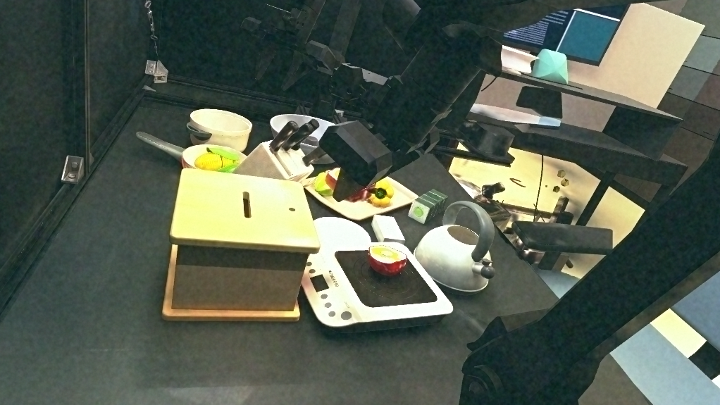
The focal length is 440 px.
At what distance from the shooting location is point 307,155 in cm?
63.4

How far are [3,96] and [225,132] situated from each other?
0.409 m

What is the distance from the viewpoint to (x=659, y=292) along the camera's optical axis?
9.19 inches

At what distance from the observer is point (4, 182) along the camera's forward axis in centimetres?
43.6

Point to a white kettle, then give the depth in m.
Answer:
[462, 271], 0.633 m

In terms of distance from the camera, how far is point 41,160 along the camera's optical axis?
0.523m

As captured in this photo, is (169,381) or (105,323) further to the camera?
(105,323)

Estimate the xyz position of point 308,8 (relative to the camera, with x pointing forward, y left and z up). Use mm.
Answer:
(799, 95, 356)

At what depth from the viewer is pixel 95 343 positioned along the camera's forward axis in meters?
0.418

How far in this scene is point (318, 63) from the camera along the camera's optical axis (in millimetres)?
834

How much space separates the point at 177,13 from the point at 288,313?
36.05 inches

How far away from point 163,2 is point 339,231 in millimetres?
788

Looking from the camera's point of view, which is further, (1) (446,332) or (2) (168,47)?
(2) (168,47)

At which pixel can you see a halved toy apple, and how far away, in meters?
(396, 260), 0.568 meters

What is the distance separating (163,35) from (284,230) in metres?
0.886

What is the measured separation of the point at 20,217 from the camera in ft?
1.592

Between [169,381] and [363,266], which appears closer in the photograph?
[169,381]

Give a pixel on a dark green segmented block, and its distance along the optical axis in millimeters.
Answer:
[418,210], 820 millimeters

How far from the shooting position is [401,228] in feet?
2.580

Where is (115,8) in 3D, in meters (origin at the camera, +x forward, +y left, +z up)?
(0.753, 0.423, 0.335)
